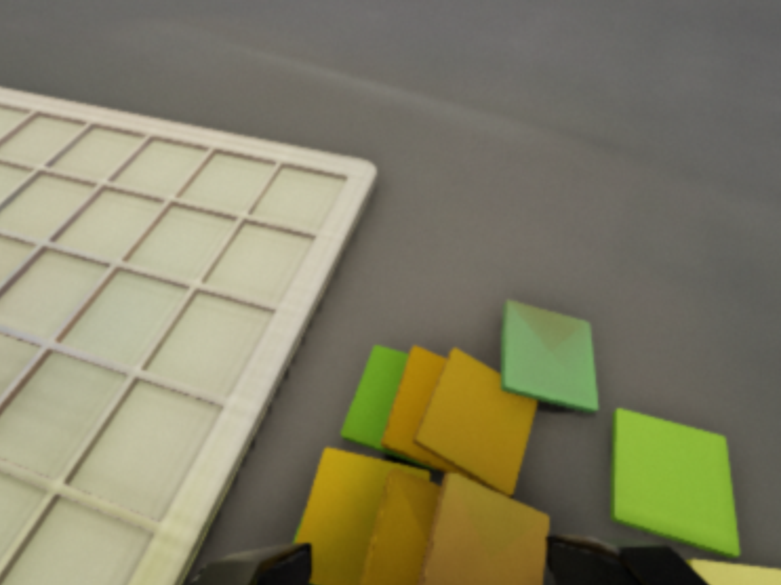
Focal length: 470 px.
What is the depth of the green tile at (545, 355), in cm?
13.4
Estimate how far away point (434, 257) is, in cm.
16.1
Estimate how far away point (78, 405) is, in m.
0.128
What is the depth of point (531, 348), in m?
0.130
